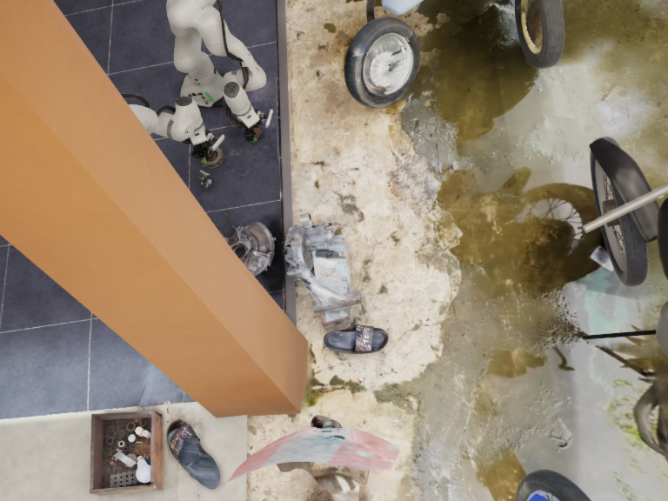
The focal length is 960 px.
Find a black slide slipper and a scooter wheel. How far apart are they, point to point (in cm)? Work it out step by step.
Black slide slipper: at (375, 342), depth ≈ 386.9 cm
Scooter wheel: at (384, 69), depth ≈ 419.7 cm
Gap in the image plane ≈ 116.3 cm
Depth gap = 419.7 − 386.9 = 32.8 cm
Total distance = √(gap in the image plane² + depth gap²) = √(116.3² + 32.8²) = 120.8 cm
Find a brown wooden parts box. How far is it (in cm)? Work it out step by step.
Pixel: (103, 484)
Edges: (125, 412), (126, 493)
Apparent span = √((126 − 125)² + (493 − 412)²) = 81 px
True span ≈ 30.9 cm
Depth = focal length × true span ÷ apparent span = 960 × 30.9 ÷ 81 = 366.2 cm
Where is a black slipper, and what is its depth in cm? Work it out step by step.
Pixel: (196, 456)
Edges: (181, 466), (204, 450)
Apparent span = √((204 − 181)² + (466 − 450)²) = 28 px
True span ≈ 10.4 cm
Depth = focal length × true span ÷ apparent span = 960 × 10.4 ÷ 28 = 356.6 cm
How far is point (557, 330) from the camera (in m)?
3.743
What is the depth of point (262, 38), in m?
4.471
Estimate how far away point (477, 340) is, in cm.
379.7
